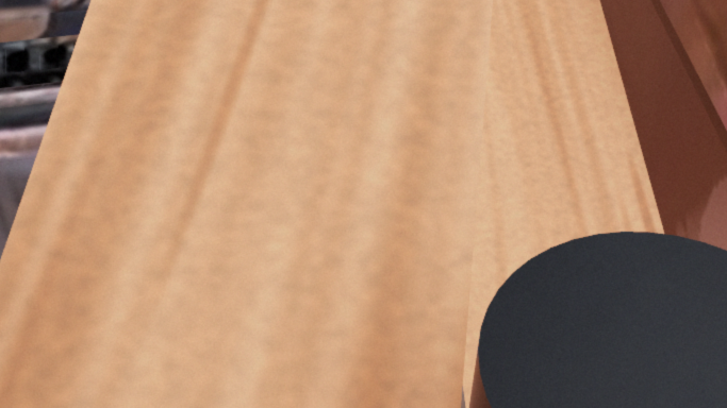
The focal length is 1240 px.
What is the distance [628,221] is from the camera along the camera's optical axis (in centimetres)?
23.9

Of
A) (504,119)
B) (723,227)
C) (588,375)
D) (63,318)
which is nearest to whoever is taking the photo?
(588,375)

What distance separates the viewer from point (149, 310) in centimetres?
10.7

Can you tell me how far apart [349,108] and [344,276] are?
20mm

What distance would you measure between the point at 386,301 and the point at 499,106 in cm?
15.5

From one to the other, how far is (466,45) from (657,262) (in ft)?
0.135

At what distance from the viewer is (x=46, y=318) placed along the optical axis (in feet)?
0.349

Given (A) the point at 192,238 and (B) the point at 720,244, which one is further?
(B) the point at 720,244

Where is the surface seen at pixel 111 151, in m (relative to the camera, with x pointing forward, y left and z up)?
(0.117, 0.024, 0.005)

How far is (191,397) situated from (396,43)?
4.4cm

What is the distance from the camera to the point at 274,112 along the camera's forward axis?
0.395 ft

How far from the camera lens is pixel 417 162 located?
0.117 meters

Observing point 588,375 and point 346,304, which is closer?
point 588,375

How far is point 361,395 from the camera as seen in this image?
0.336ft

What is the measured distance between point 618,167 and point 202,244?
0.152 metres

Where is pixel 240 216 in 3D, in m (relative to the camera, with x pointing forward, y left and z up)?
(0.113, 0.011, -0.001)

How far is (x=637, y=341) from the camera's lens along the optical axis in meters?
0.087

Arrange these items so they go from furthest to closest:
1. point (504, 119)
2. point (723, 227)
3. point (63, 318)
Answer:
1. point (723, 227)
2. point (504, 119)
3. point (63, 318)

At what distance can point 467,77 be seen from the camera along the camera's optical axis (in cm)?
12.3

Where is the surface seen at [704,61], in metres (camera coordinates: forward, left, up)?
(0.301, -0.082, 0.034)

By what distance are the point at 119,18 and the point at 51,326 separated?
1.47 inches

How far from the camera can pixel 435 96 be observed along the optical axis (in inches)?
4.79

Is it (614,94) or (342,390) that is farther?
(614,94)
